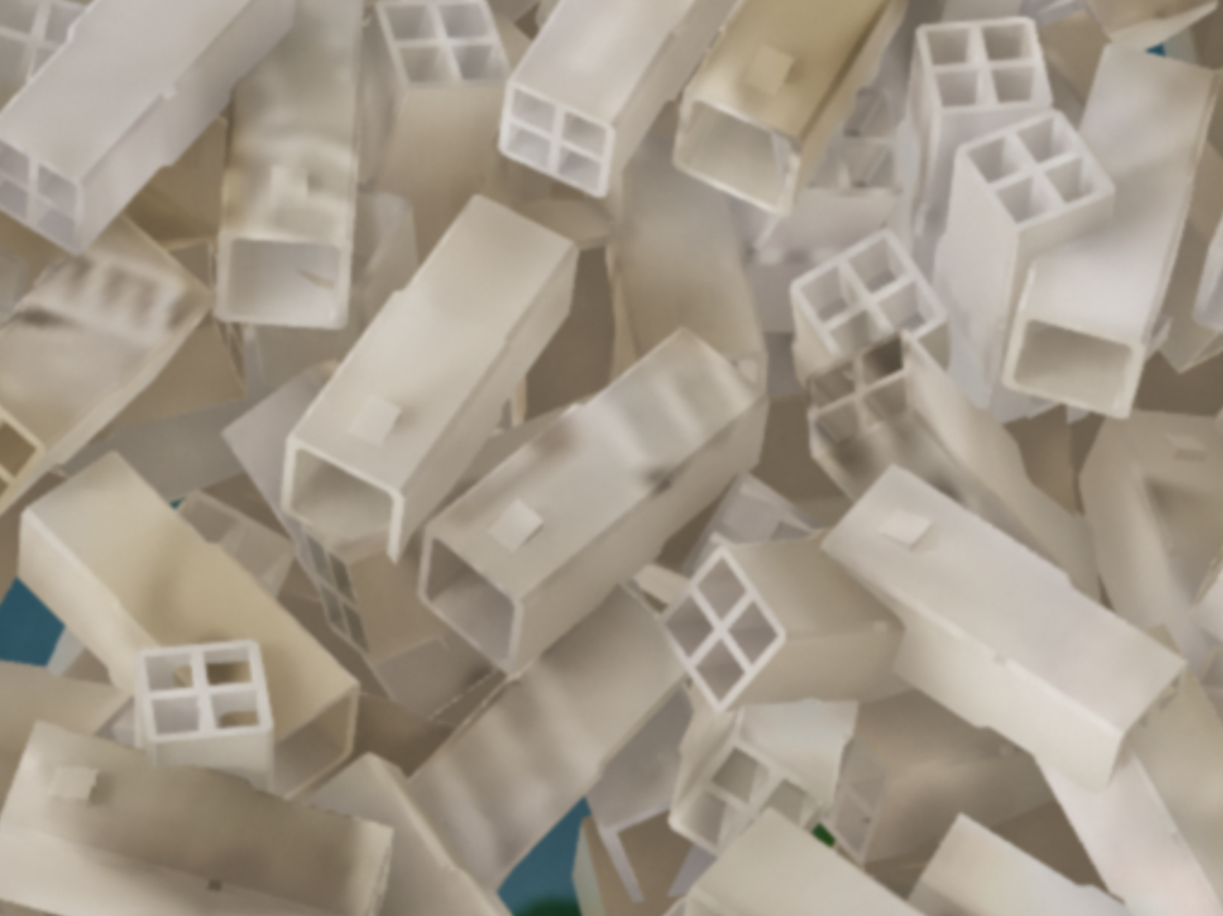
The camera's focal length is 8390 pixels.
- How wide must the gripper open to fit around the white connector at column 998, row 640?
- About 1.3 cm, judging by the image.
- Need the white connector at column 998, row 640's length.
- It's 2.6 cm long.
